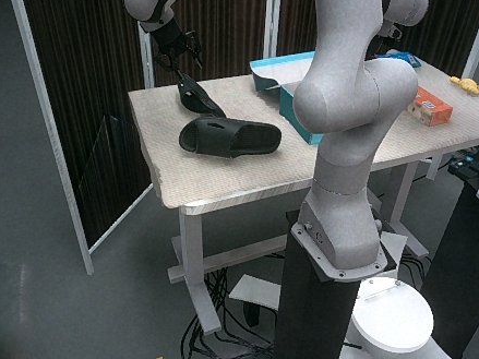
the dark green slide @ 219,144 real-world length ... 0.27 m
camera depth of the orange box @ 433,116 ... 1.34 m
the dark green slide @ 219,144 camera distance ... 1.12 m
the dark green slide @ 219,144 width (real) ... 0.11 m
